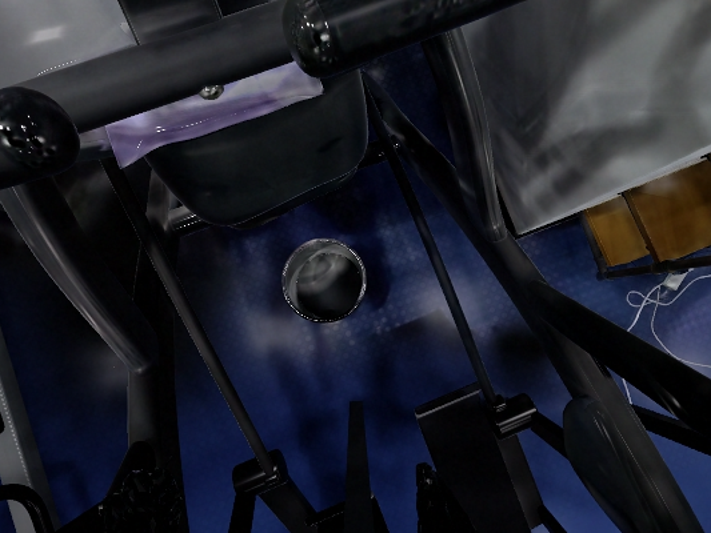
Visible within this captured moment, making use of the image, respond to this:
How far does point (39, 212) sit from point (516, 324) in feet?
4.344

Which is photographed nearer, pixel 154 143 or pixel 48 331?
pixel 154 143

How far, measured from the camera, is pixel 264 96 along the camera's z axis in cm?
43.3

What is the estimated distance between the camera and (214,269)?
143.0cm

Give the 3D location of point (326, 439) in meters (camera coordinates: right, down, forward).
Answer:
(-0.094, 0.570, 1.371)

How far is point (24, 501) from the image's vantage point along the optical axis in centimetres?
113.0

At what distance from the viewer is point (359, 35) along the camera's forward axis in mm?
190

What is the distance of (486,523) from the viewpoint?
3.408ft

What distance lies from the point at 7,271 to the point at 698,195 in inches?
82.11

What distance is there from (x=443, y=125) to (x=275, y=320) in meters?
0.914

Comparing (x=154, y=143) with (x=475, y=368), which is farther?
(x=475, y=368)

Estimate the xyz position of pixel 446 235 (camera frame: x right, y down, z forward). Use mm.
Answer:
(323, -110, 1446)

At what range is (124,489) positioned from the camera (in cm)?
7.7

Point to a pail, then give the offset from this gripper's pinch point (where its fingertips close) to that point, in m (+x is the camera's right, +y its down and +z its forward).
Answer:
(336, 292), offset (-0.048, 0.041, 1.327)

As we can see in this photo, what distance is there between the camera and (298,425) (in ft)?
4.512

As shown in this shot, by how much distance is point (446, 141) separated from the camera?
1.483 m

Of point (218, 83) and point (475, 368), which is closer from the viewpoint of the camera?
point (218, 83)

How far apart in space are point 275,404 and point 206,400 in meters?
0.225
